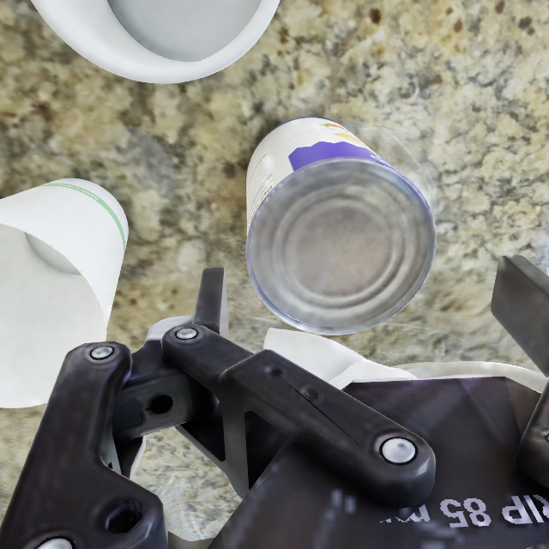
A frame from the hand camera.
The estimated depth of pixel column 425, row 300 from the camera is 0.332 m.
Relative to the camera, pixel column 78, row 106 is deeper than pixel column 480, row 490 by 0.192 m.
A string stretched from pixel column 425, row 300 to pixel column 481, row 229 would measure 0.059 m.
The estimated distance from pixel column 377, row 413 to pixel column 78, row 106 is 0.251 m.
